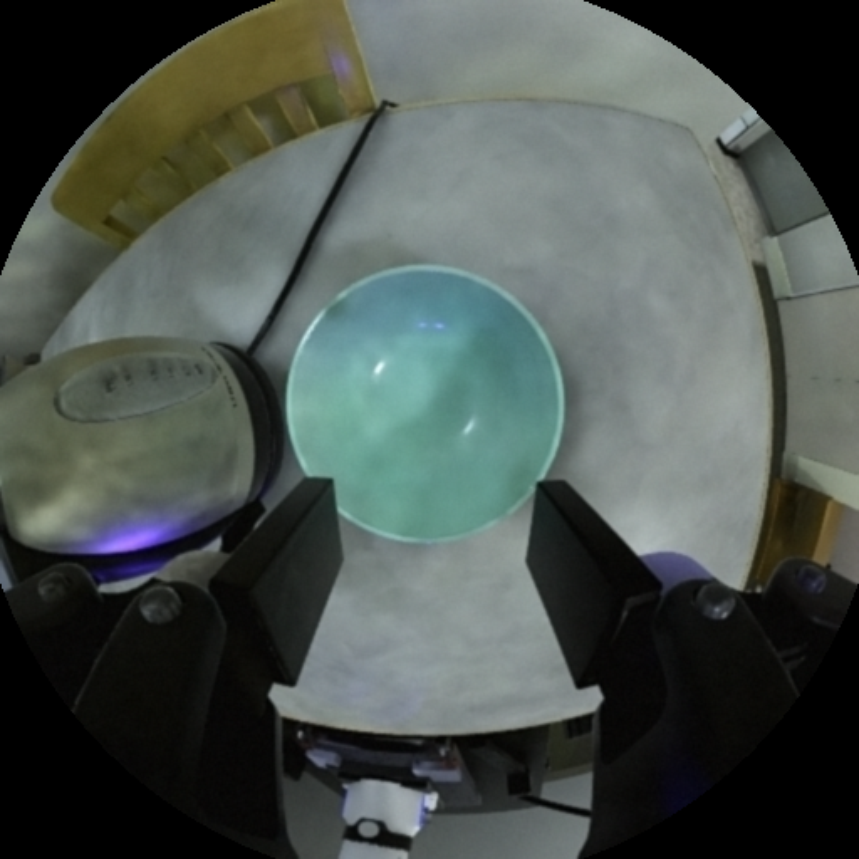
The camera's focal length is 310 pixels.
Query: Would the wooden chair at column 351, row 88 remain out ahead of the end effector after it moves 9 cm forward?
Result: yes
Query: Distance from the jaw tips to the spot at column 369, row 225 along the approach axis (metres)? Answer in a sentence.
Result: The approach depth from the fingertips to the spot at column 369, row 225 is about 0.18 m.
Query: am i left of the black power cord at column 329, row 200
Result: no
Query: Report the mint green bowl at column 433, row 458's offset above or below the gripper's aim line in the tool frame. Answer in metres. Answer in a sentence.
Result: The up/down move of the end effector in its own frame that lines it up with the mint green bowl at column 433, row 458 is 0.03 m down.
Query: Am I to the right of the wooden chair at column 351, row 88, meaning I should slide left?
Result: yes
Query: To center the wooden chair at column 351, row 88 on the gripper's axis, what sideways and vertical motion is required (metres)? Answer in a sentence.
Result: The in-plane displacement from the gripper axis to the wooden chair at column 351, row 88 amounts to 0.08 m left and 0.32 m up.
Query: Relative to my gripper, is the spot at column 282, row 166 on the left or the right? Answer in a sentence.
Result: The lateral correction needed for the spot at column 282, row 166 is to the left.
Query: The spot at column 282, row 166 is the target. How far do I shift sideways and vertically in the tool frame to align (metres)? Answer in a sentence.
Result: To line the gripper up with the spot at column 282, row 166 in its own frame, it should move 0.14 m left and 0.24 m up.
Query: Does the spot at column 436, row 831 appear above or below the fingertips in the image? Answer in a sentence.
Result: The spot at column 436, row 831 appears below the fingertips in the image.
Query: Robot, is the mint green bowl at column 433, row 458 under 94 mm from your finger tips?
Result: no
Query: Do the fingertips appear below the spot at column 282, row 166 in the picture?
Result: Yes.
